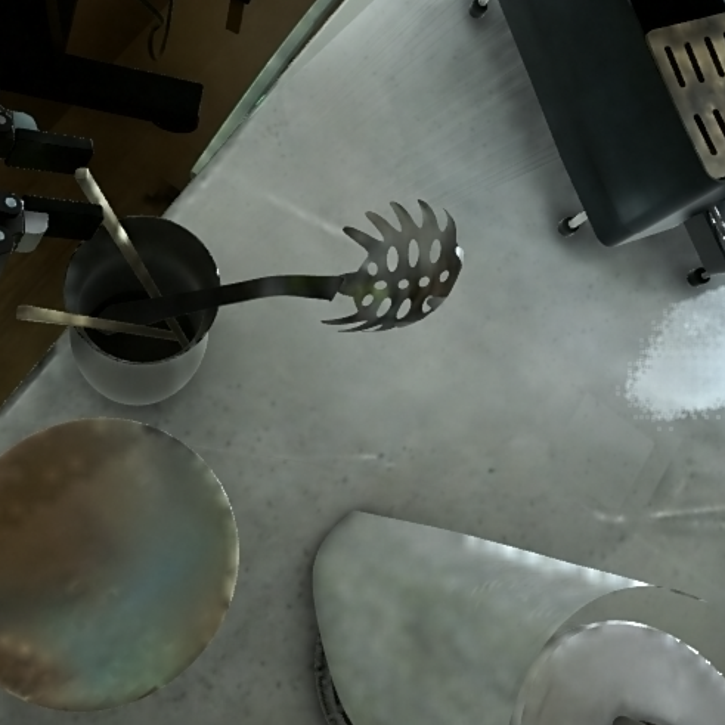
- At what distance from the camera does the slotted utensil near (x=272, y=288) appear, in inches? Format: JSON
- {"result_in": 17.0}
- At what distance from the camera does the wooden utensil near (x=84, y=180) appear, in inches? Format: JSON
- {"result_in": 16.8}
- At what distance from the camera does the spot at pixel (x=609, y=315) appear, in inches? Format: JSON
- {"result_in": 28.3}
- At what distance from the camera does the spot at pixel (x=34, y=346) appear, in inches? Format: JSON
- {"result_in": 58.6}
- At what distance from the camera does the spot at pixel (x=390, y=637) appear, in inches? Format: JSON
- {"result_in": 19.5}
